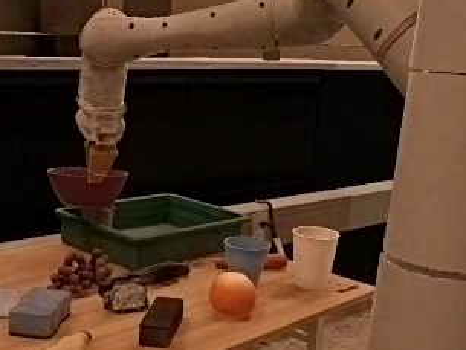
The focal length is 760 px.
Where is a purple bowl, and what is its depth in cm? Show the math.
Position in the image: (98, 196)
Opposite edges: (52, 186), (120, 191)
Apparent size = √((120 - 52)² + (191 - 186)²) = 68 px
Physical size ≈ 13.0 cm
Distance from the camera = focal length × physical size / apparent size = 760 × 13.0 / 68 = 145.3 cm
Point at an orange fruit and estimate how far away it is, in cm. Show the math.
Position in the image: (228, 298)
Opposite edges: (209, 294), (256, 294)
Apparent size = 256 - 209 = 47 px
Physical size ≈ 7.8 cm
Distance from the camera = focal length × physical size / apparent size = 760 × 7.8 / 47 = 126.1 cm
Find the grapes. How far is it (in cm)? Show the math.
Position in the image: (95, 275)
Opposite edges: (50, 276), (109, 268)
Apparent size = √((109 - 50)² + (276 - 268)²) = 60 px
Physical size ≈ 11.0 cm
Distance from the camera = focal length × physical size / apparent size = 760 × 11.0 / 60 = 139.3 cm
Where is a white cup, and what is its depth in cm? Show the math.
Position in the image: (312, 251)
Opposite edges: (316, 226), (316, 290)
Apparent size = 290 - 226 = 64 px
Physical size ≈ 12.6 cm
Distance from the camera = focal length × physical size / apparent size = 760 × 12.6 / 64 = 149.6 cm
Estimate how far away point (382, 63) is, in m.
1.05
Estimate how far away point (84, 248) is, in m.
1.54
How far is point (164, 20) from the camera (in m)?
1.24
